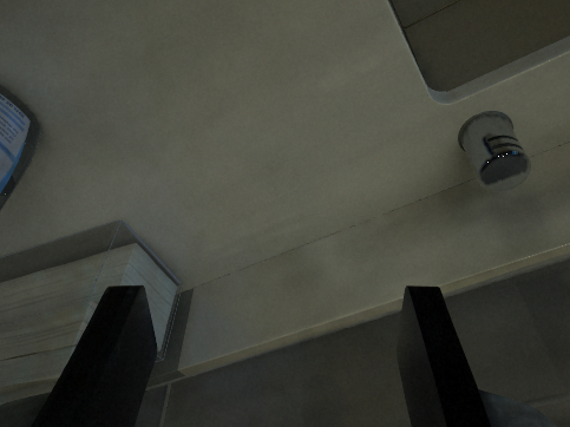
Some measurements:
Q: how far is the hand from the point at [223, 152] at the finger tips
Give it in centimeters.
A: 33.0 centimeters.
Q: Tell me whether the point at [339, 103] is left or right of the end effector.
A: Right.
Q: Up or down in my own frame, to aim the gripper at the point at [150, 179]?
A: Down.
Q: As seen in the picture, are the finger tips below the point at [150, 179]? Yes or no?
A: Yes.
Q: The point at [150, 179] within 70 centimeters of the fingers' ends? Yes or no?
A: Yes.
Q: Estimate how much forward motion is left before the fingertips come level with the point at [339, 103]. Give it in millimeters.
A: 296 millimeters.
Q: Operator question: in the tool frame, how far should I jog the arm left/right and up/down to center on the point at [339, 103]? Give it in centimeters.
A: 3.8 centimeters right / 5.7 centimeters down.
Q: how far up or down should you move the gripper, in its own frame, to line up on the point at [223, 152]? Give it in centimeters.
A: 10.7 centimeters down.
